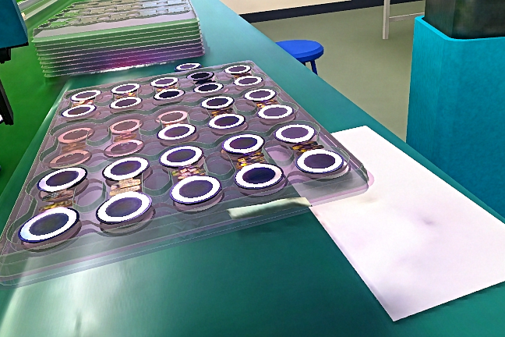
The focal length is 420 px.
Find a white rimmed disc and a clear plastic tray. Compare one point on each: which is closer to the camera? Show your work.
White rimmed disc: pixel (195, 186), depth ~ 35.5 cm
Clear plastic tray: pixel (178, 227), depth ~ 31.9 cm
Comparison: 31.9 < 35.5
Answer: clear plastic tray
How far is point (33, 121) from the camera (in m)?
0.631
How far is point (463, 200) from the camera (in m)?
0.340
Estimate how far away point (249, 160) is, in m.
0.392
